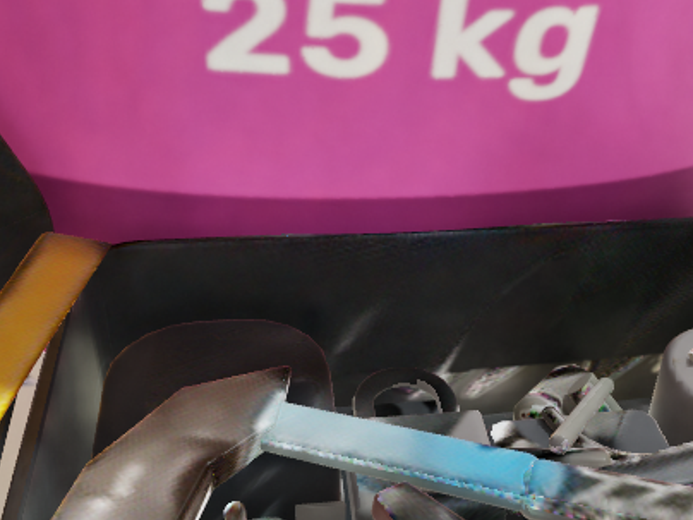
Of the hammer at [153, 481] and the surface at [362, 232], nearest the camera position is the hammer at [153, 481].
Of the surface at [59, 364] and the surface at [378, 515], nearest the camera position is the surface at [378, 515].
From the look of it, the surface at [251, 4] is 25.2 cm from the camera.
The surface at [544, 74] has a depth from the camera of 26.7 cm.
